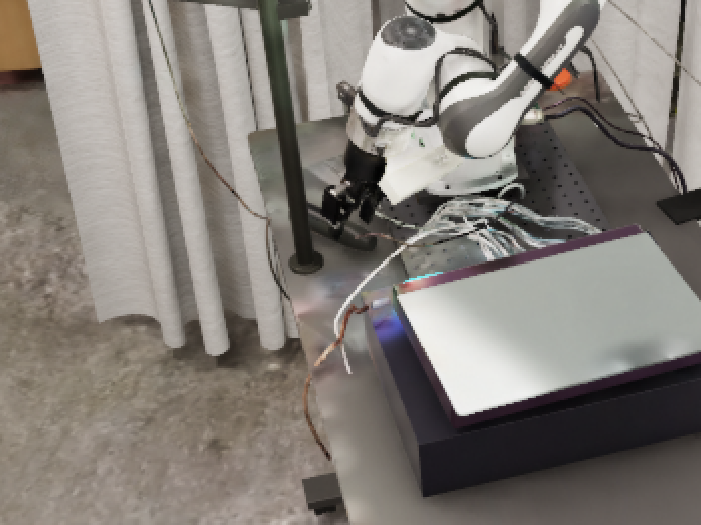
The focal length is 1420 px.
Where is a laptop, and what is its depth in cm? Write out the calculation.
Position in the image: (466, 324)
Edge pixels: (419, 357), (686, 285)
Size in the image = √((686 − 419)² + (357 − 285)²) = 277 px
True size ≈ 34.6 cm
Distance from the camera = focal length × true size ÷ size in the image = 1420 × 34.6 ÷ 277 = 177.4 cm
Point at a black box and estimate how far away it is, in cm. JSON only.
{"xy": [444, 471], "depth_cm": 169.3}
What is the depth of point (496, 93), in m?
1.811
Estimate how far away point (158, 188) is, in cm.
291.9
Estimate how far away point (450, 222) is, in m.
2.078
